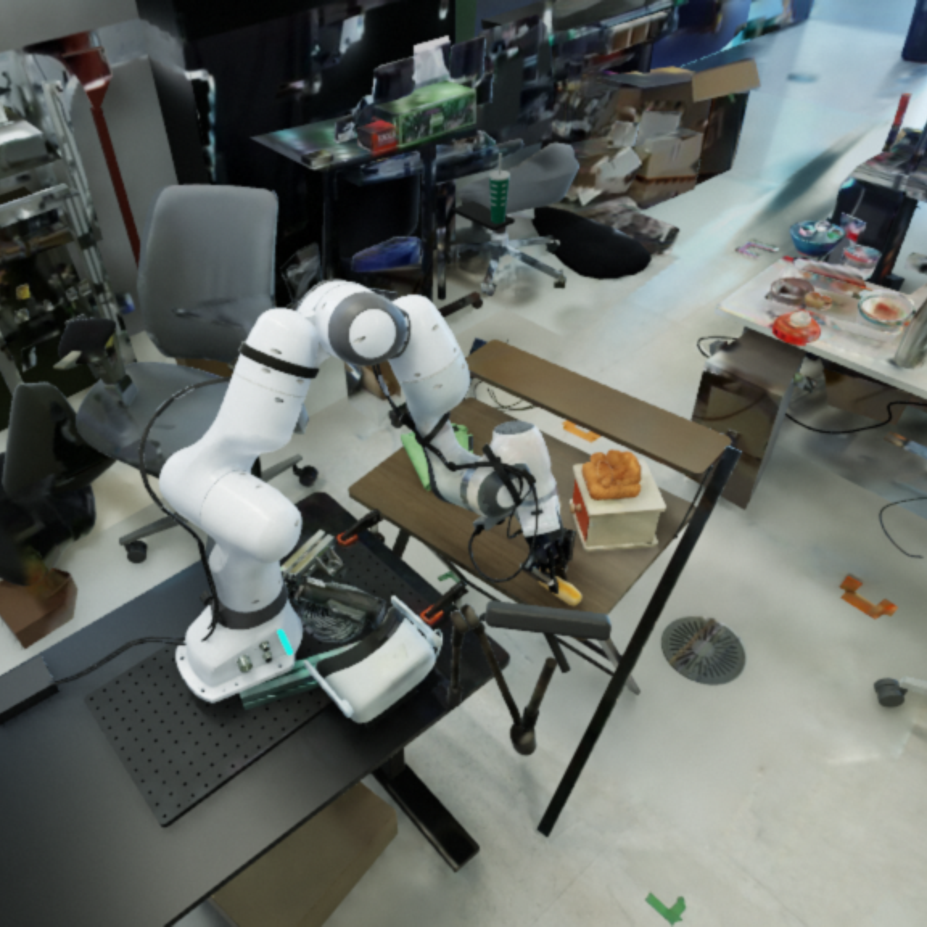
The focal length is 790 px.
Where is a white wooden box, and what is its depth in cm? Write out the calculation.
Position in the image: (612, 517)
Endpoints: (569, 509), (663, 501)
Span in the image = √((663 − 569)² + (509 − 501)²) = 94 px
Actual span ≈ 18.1 cm
Distance = focal length × actual span ÷ span in the image = 790 × 18.1 ÷ 94 = 152.1 cm
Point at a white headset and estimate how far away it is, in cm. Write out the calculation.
Position in the image: (387, 662)
Endpoints: (330, 696), (425, 624)
Span in the image = √((425 − 330)² + (696 − 624)²) = 119 px
Actual span ≈ 19.7 cm
Distance = focal length × actual span ÷ span in the image = 790 × 19.7 ÷ 119 = 130.8 cm
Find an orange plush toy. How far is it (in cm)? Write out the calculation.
Position in the image: (626, 467)
Endpoints: (582, 476), (640, 472)
Span in the image = √((640 − 582)² + (476 − 472)²) = 58 px
Actual span ≈ 11.1 cm
Distance = focal length × actual span ÷ span in the image = 790 × 11.1 ÷ 58 = 151.2 cm
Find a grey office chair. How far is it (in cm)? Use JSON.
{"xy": [198, 309], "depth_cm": 243.7}
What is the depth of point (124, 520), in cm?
281.0
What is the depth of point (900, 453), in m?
2.76
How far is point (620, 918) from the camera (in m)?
1.76
